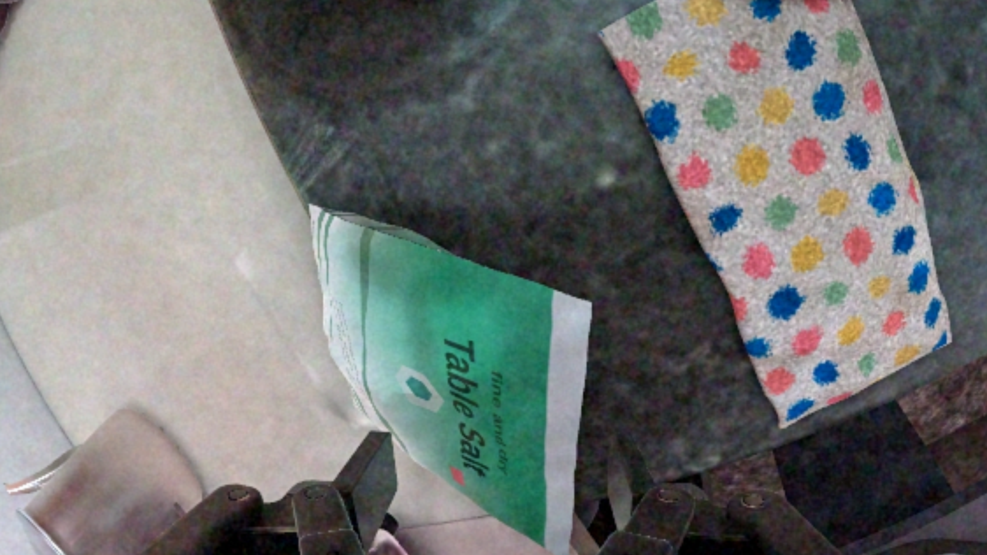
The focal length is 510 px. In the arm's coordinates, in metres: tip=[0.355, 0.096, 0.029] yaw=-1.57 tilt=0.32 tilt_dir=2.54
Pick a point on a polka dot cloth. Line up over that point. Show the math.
Polka dot cloth: pixel (796, 271)
Going straight down, the gripper lands at: (506, 440)
Gap right in the image: about 0.107 m
Gap up in the image: about 0.040 m
Image right, in the arm's axes = (cos(yaw), sin(yaw)) = (cos(-1.57), sin(-1.57)) = (0.001, -1.000)
Image up, in the arm's axes = (-sin(yaw), cos(yaw)) = (1.000, 0.001)
Move = gap right * image right + gap up * image up = 0.107 * (0.001, -1.000) + 0.040 * (1.000, 0.001) = (0.040, -0.107) m
Goal = tip + move = (0.355, 0.096) + (0.040, -0.107) = (0.395, -0.011) m
Length of the move = sqrt(0.040^2 + (-0.107)^2) = 0.114 m
Lined up to begin with (within 0.02 m)? 0.114 >= 0.02, so no
